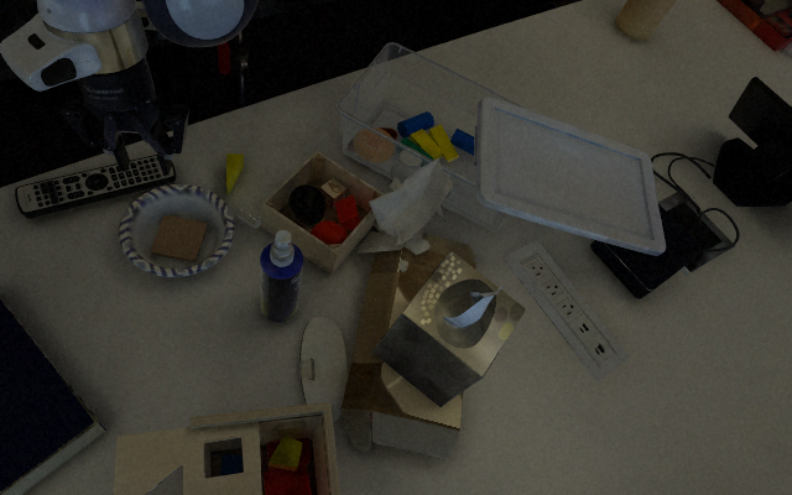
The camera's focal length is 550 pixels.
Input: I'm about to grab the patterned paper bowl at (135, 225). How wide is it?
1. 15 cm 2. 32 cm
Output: 1
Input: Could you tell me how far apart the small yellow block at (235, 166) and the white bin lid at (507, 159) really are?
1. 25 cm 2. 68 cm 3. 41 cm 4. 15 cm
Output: 3
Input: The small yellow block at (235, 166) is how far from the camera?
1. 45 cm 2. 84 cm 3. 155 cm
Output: 2
